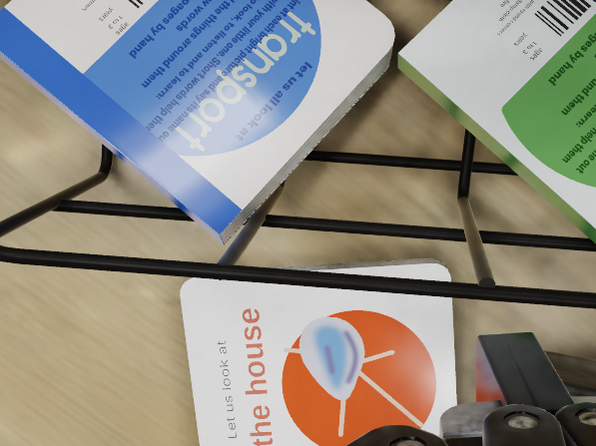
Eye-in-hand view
**Is the gripper lined up with the black wire holder @ (259,220) to within 0.03 metres?
[1] Yes
[2] No**
2

**Say how far the tool tip is from point (409,171).
[1] 0.083 metres
[2] 0.254 metres
[3] 0.145 metres
[4] 0.444 metres**
3

**0.05 metres forward along the gripper axis — would that still leave it short of the black wire holder @ (259,220)?
[1] No
[2] Yes**
2

**In the direction the gripper is pointing, how far off is point (463,239)?
[1] 0.055 metres
[2] 0.092 metres**
2

